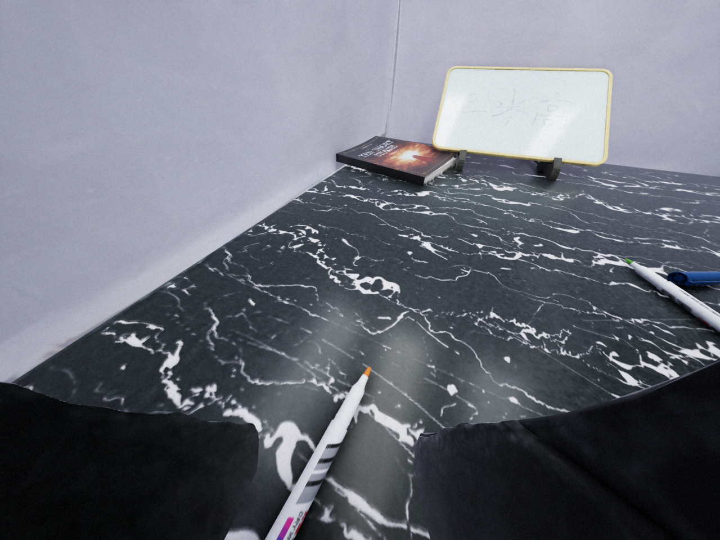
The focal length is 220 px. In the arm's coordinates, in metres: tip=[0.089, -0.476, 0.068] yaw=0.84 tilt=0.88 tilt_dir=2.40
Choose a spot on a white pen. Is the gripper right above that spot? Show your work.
White pen: at (286, 522)
Spot straight below the gripper: (344, 453)
Offset right in the picture ~ -0.022 m
Offset up in the picture ~ -0.023 m
Picture right, in the arm's axes = (cos(yaw), sin(yaw)) = (cos(0.84), sin(0.84)) = (0.667, 0.745)
Picture up, in the arm's axes = (-sin(yaw), cos(yaw)) = (-0.745, 0.667)
Move = offset right * picture right + offset up * picture up = -0.022 * (0.667, 0.745) + (-0.023) * (-0.745, 0.667) = (0.002, -0.032) m
New position = tip + move = (0.089, -0.476) + (0.002, -0.032) = (0.091, -0.508) m
Distance to move = sqrt(0.002**2 + (-0.032)**2) = 0.032 m
Lined up (within 0.02 m)? 0.032 >= 0.02, so no
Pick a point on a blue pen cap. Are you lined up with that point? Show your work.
Blue pen cap: at (689, 276)
Spot straight below the gripper: (344, 453)
Offset right in the picture ~ 0.306 m
Offset up in the picture ~ 0.120 m
Picture right, in the arm's axes = (cos(yaw), sin(yaw)) = (cos(0.84), sin(0.84)) = (0.667, 0.745)
Picture up, in the arm's axes = (-sin(yaw), cos(yaw)) = (-0.745, 0.667)
Move = offset right * picture right + offset up * picture up = 0.306 * (0.667, 0.745) + 0.120 * (-0.745, 0.667) = (0.115, 0.308) m
New position = tip + move = (0.089, -0.476) + (0.115, 0.308) = (0.204, -0.168) m
Distance to move = sqrt(0.115**2 + 0.308**2) = 0.329 m
Lined up (within 0.02 m)? 0.329 >= 0.02, so no
